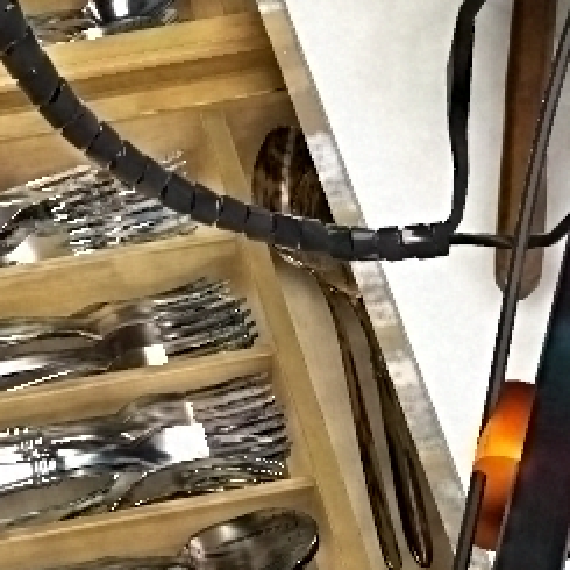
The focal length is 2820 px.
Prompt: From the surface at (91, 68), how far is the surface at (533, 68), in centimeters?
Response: 26.7

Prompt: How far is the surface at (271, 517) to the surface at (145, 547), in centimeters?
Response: 5.2

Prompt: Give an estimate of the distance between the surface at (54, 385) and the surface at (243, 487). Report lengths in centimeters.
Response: 9.2

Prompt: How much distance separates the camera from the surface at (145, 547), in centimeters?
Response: 113.9

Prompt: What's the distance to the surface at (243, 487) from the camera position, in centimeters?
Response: 113.1

